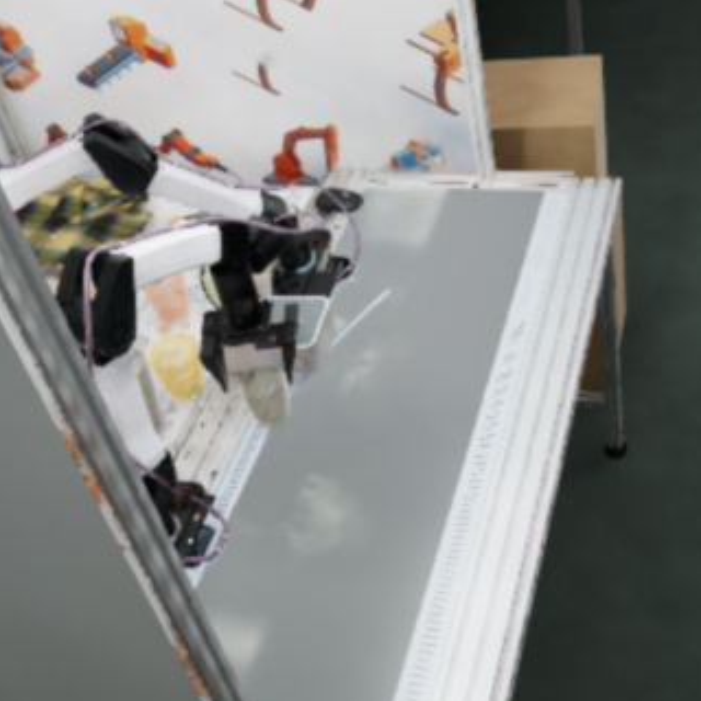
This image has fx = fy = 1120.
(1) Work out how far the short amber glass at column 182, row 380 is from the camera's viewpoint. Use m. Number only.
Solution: 1.80
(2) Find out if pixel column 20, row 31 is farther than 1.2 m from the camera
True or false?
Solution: true
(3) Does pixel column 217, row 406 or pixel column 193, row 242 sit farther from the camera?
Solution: pixel column 217, row 406
